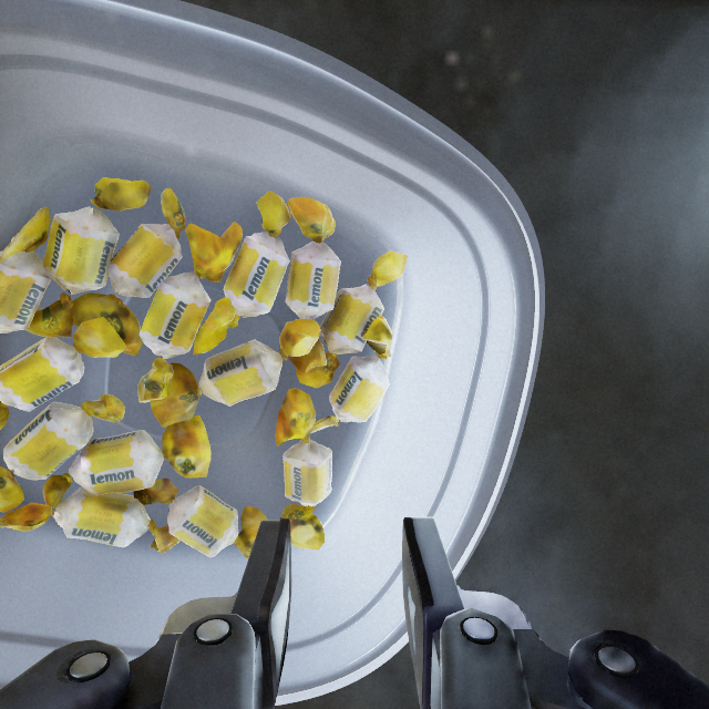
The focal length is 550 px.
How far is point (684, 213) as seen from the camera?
0.719 ft

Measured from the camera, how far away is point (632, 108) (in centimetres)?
20.1

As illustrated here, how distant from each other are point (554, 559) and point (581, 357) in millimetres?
96

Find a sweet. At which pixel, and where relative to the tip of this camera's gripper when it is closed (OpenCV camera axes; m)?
(302,465), offset (-0.016, -0.010, 0.053)

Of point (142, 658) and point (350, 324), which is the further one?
point (350, 324)

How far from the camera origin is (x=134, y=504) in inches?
6.88

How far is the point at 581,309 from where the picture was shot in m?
0.218

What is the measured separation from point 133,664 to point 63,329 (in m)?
0.104

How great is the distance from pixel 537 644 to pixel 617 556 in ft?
0.657

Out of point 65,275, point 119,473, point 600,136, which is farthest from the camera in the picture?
point 600,136

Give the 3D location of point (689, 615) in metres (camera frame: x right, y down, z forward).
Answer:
(0.176, 0.137, 0.287)

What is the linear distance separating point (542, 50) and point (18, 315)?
0.607ft

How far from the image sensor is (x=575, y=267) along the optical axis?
8.34 inches

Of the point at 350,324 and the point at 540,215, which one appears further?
the point at 540,215

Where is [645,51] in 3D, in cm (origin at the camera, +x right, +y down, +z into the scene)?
(10.4, -10.9, 19.6)

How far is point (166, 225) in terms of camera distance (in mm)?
159

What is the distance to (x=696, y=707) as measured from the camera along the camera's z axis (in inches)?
2.82

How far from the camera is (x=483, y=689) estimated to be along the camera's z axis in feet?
0.243
